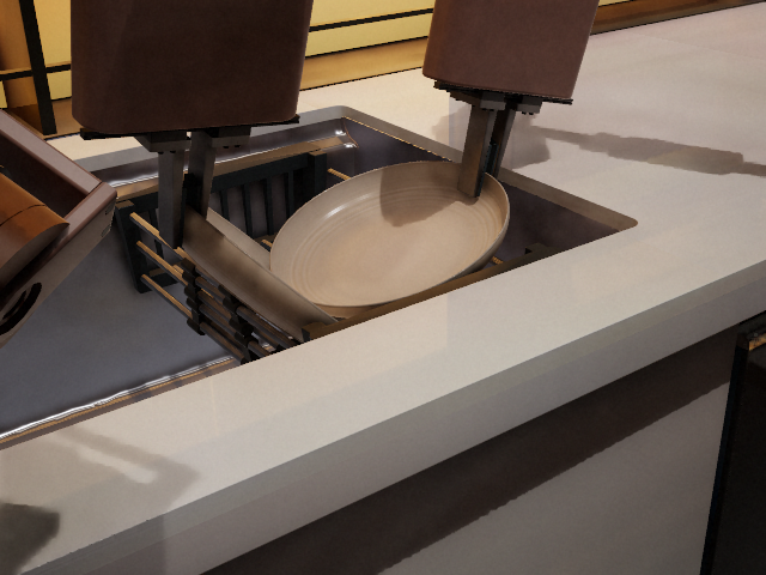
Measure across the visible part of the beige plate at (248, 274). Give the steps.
Actual size ≈ 10.7 cm
Opposite edges: (184, 220), (313, 323)
Apparent size = √((313 − 184)² + (323 − 220)²) = 165 px
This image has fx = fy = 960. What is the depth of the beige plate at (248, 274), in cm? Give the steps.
Distance from the camera = focal length × actual size ÷ apparent size = 960 × 10.7 ÷ 165 = 62.3 cm
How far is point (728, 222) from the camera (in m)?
0.692
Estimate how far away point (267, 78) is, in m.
0.591
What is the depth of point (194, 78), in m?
0.561
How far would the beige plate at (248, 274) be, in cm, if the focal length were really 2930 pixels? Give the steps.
Distance from the camera = focal length × actual size ÷ apparent size = 2930 × 10.7 ÷ 165 = 190.0 cm
